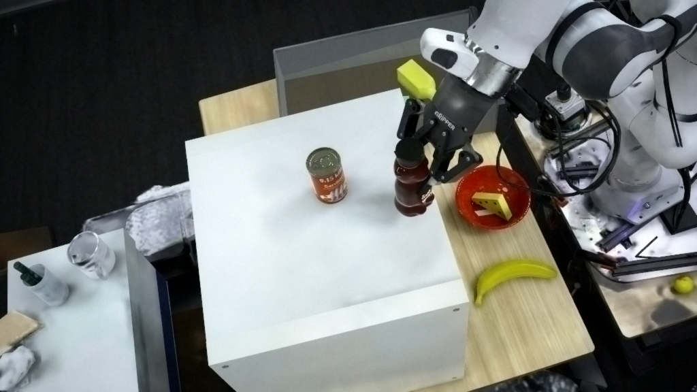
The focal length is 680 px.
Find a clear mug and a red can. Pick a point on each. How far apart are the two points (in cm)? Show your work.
Clear mug: at (99, 253), depth: about 155.2 cm
Red can: at (325, 167), depth: about 103.1 cm
Difference in the image plane: about 56.0 cm
Depth difference = 155.2 - 103.1 = 52.1 cm
Straight-line distance = sqrt(difference in the image plane^2 + depth difference^2) = sqrt(56.0^2 + 52.1^2) = 76.5 cm
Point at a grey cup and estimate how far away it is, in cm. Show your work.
Location: (52, 292)
Edge pixels: (37, 295), (54, 274)
Apparent span = sqrt((54 - 37)^2 + (295 - 274)^2) = 27 px
Actual span: about 5.8 cm
Depth = focal length * actual span / apparent span = 680 * 5.8 / 27 = 146.1 cm
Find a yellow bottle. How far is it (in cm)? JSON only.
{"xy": [414, 75], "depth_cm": 166.9}
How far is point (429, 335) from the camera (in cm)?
107.5
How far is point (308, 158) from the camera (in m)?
1.042
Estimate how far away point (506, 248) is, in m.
1.463
